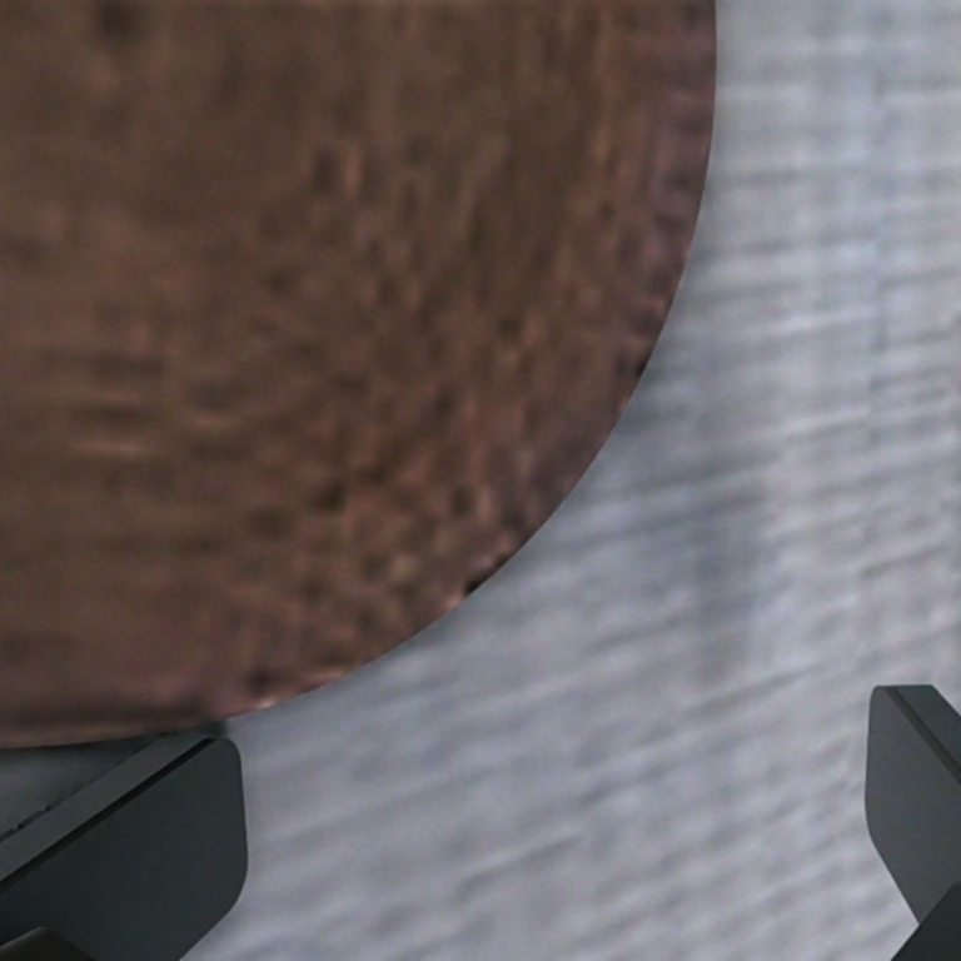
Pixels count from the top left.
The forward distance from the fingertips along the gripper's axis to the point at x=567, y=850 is 0.01m.
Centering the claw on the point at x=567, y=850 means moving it 0.00m right and 0.02m down.
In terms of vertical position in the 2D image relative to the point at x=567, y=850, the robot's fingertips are further up.
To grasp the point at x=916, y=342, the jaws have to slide right.
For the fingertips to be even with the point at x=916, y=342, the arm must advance 0.04m.
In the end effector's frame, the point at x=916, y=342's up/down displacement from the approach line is 0.05m up.
